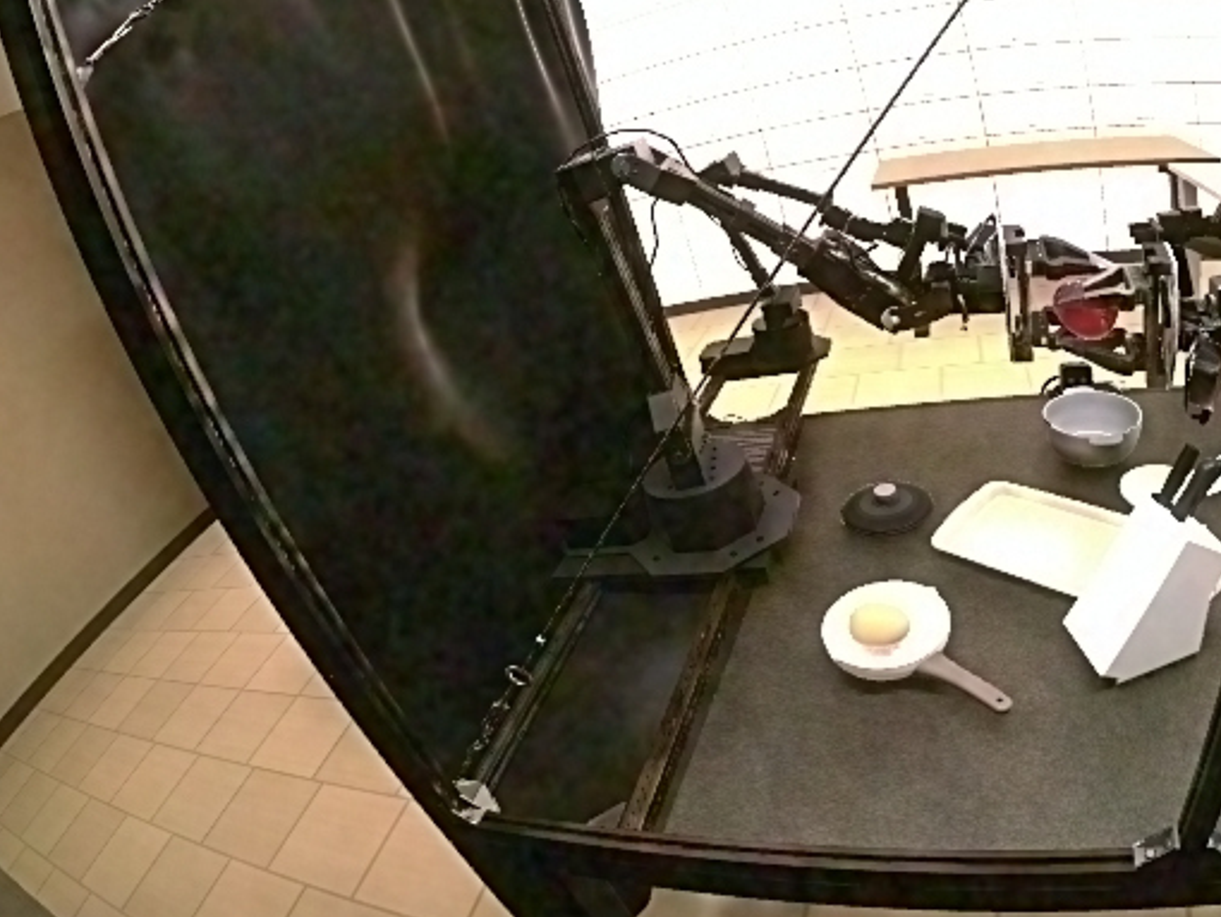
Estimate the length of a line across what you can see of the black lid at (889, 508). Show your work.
Real span ~ 11.1 cm
Edge pixels: (840, 508), (933, 508)
Apparent span = 933 - 840 = 93 px
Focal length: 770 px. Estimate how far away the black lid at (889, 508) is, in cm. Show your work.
Distance from the camera = focal length * real span / apparent span = 770 * 11.1 / 93 = 91.9 cm
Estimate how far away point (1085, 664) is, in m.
0.612
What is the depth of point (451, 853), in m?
1.615
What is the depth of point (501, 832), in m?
0.625
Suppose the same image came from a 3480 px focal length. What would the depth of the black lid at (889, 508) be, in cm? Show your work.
Distance from the camera = focal length * real span / apparent span = 3480 * 11.1 / 93 = 415.4 cm
